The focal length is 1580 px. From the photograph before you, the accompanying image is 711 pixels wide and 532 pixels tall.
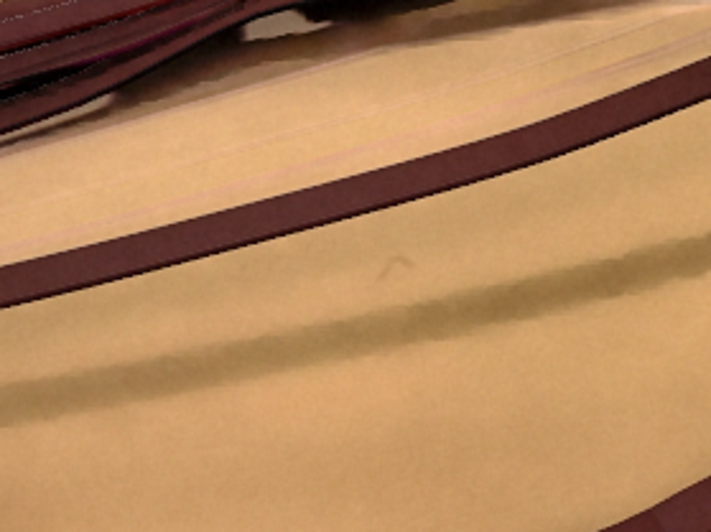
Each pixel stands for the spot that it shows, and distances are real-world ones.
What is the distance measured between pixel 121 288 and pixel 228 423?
69 millimetres

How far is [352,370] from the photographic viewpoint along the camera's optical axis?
47.6cm

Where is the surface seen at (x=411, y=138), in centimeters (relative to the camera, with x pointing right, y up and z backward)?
(1.9, 4.4, -54.6)

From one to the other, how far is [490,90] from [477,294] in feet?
0.325

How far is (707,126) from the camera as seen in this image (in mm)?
534

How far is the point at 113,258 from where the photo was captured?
0.463 m

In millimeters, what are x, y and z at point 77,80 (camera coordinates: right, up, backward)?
(-97, 66, -575)

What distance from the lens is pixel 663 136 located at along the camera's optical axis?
533mm

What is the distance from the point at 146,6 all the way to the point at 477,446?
22.3cm

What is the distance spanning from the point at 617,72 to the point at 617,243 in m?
0.086

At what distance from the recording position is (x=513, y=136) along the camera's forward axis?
18.39 inches

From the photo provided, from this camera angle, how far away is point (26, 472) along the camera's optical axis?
46.5 centimetres

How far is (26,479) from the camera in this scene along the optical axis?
18.24 inches

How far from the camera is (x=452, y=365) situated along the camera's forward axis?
47.3cm

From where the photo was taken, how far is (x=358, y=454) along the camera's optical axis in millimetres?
454

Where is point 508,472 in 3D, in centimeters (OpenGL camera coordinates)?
(4.3, -5.8, -44.3)
